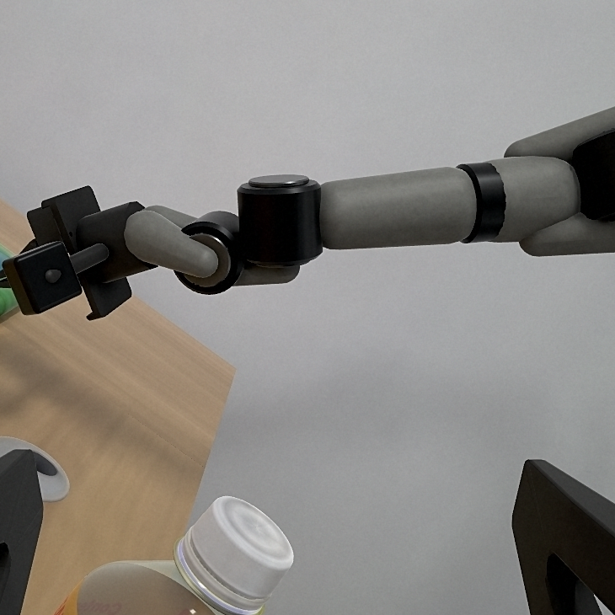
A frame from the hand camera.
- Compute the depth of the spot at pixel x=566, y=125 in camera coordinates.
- 58.6 cm
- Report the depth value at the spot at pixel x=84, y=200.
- 58.2 cm
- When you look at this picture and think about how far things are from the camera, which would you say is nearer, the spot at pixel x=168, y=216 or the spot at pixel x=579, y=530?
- the spot at pixel x=579, y=530
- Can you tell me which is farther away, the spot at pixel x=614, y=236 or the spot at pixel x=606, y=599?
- the spot at pixel x=614, y=236
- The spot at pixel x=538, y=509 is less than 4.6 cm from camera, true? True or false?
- false
